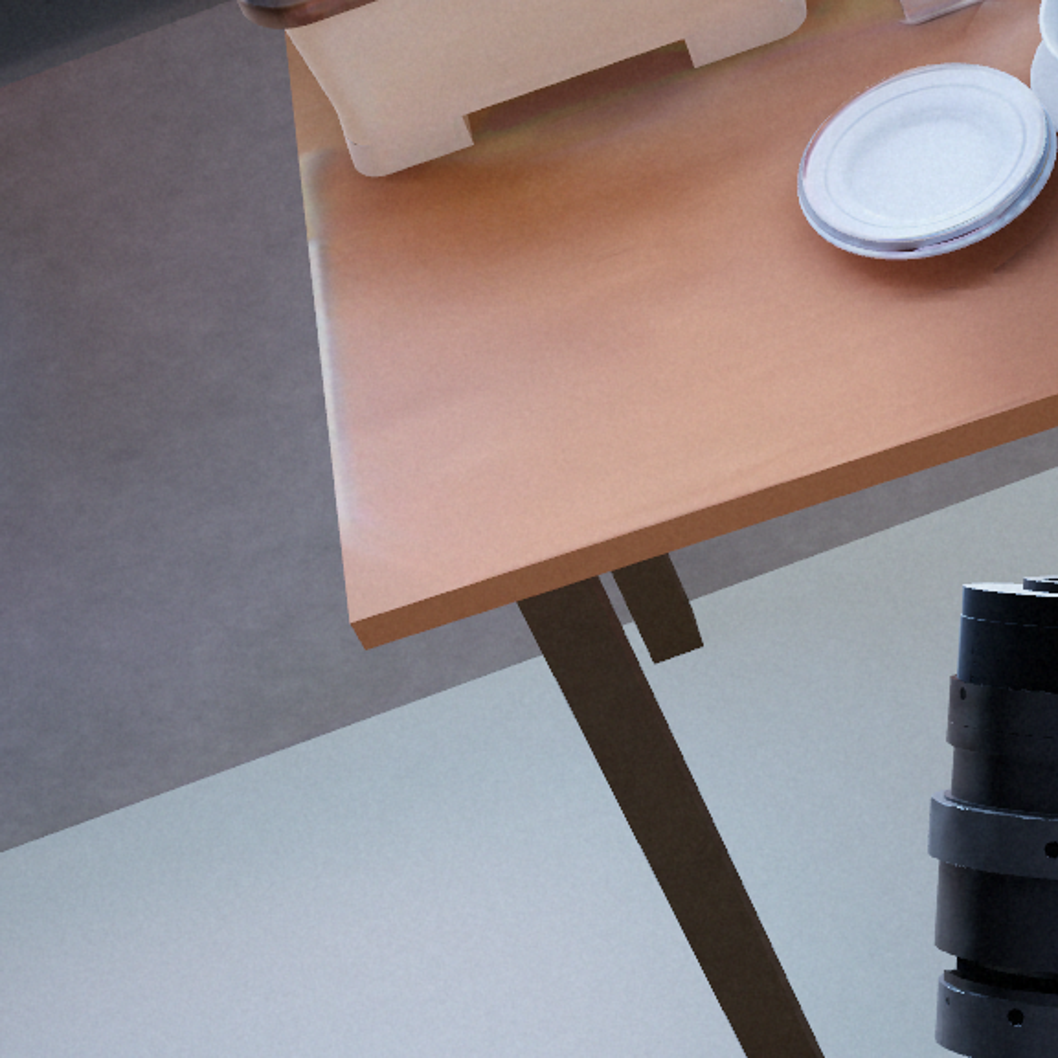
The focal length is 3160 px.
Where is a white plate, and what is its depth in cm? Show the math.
Location: (913, 140)
Edges: (812, 209), (1035, 97)
Apparent size = sqrt((1035 - 812)^2 + (209 - 97)^2) = 250 px
True size ≈ 14.7 cm
Depth = focal length * true size / apparent size = 3160 * 14.7 / 250 = 185.8 cm
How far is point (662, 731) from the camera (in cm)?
196.6
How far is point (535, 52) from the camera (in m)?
1.971
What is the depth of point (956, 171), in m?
1.846
